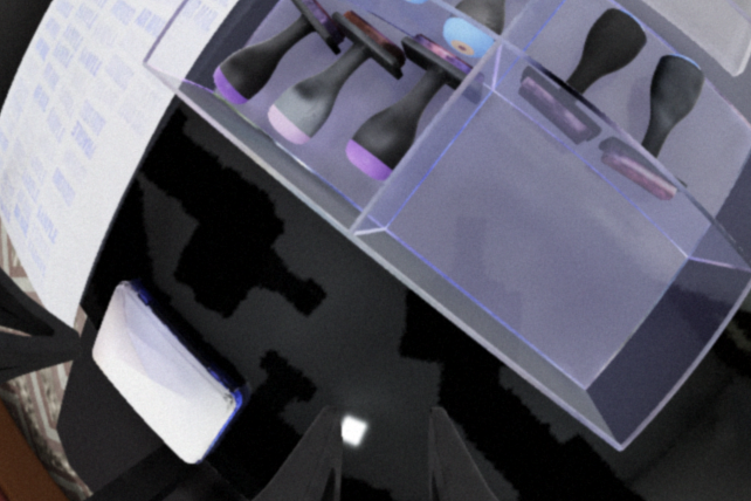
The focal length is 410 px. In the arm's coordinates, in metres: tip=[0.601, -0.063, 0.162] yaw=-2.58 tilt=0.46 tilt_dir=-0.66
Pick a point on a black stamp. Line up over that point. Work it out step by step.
Black stamp: pixel (673, 75)
Going straight down, the gripper lands at: (422, 334)
Error right in the picture ~ 0.106 m
Error up in the picture ~ 0.112 m
Picture right, in the arm's axes = (cos(yaw), sin(yaw)) = (cos(-2.58), sin(-2.58)) = (-0.846, -0.533)
Picture up, in the arm's axes = (-sin(yaw), cos(yaw)) = (0.533, -0.846)
Move = error right * picture right + error up * picture up = 0.106 * (-0.846, -0.533) + 0.112 * (0.533, -0.846) = (-0.030, -0.151) m
Target = tip + move = (0.601, -0.063) + (-0.030, -0.151) = (0.571, -0.214) m
Length of the move = sqrt((-0.030)**2 + (-0.151)**2) = 0.154 m
Lined up before the move (within 0.02 m)? 0.154 >= 0.02, so no
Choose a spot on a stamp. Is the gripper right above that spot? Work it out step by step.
Stamp: pixel (240, 77)
Going straight down, the gripper lands at: (422, 334)
Error right in the picture ~ -0.078 m
Error up in the picture ~ 0.114 m
Picture right, in the arm's axes = (cos(yaw), sin(yaw)) = (cos(-2.58), sin(-2.58)) = (-0.846, -0.533)
Picture up, in the arm's axes = (-sin(yaw), cos(yaw)) = (0.533, -0.846)
Move = error right * picture right + error up * picture up = -0.078 * (-0.846, -0.533) + 0.114 * (0.533, -0.846) = (0.127, -0.055) m
Target = tip + move = (0.601, -0.063) + (0.127, -0.055) = (0.728, -0.118) m
Length of the move = sqrt(0.127**2 + (-0.055)**2) = 0.138 m
Lined up (within 0.02 m)? 0.138 >= 0.02, so no
